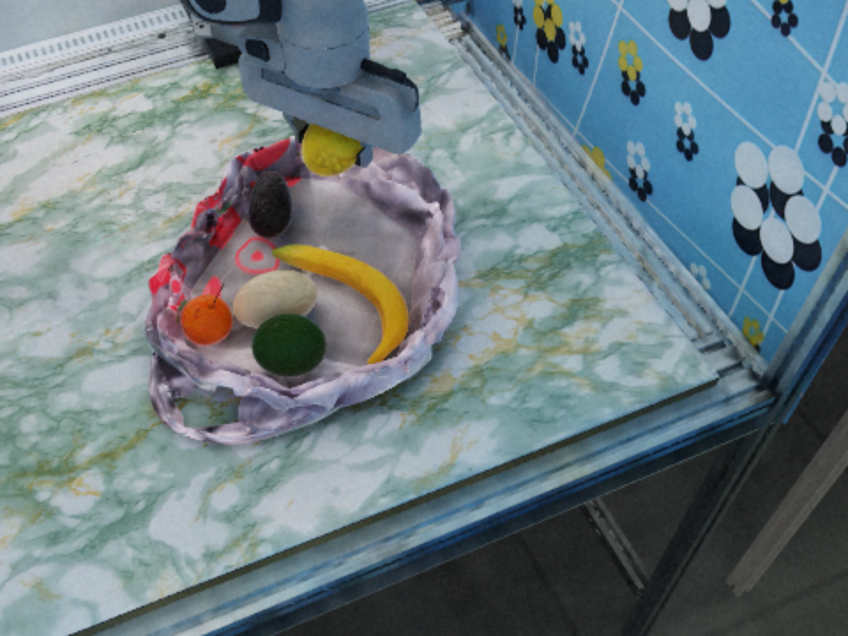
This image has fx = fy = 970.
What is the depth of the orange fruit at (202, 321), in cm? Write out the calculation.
Physical size: about 5.2 cm
Endpoints: (183, 331), (229, 308)
Size in pixels = sqrt((229 - 183)^2 + (331 - 308)^2) = 51 px
Depth = focal length * physical size / size in pixels = 970 * 5.2 / 51 = 98.9 cm
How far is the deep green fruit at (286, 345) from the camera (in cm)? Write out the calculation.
Physical size: about 7.4 cm
Endpoints: (251, 345), (326, 345)
Size in pixels = 326 - 251 = 75 px
Depth = focal length * physical size / size in pixels = 970 * 7.4 / 75 = 95.7 cm
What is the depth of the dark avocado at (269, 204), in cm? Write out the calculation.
Physical size: about 4.9 cm
Endpoints: (249, 204), (293, 204)
Size in pixels = 293 - 249 = 44 px
Depth = focal length * physical size / size in pixels = 970 * 4.9 / 44 = 108.0 cm
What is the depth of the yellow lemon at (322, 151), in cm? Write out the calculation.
Physical size: about 6.0 cm
Endpoints: (302, 144), (354, 163)
Size in pixels = sqrt((354 - 302)^2 + (163 - 144)^2) = 55 px
Depth = focal length * physical size / size in pixels = 970 * 6.0 / 55 = 105.8 cm
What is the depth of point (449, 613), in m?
1.597
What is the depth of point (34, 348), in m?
1.017
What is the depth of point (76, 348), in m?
1.015
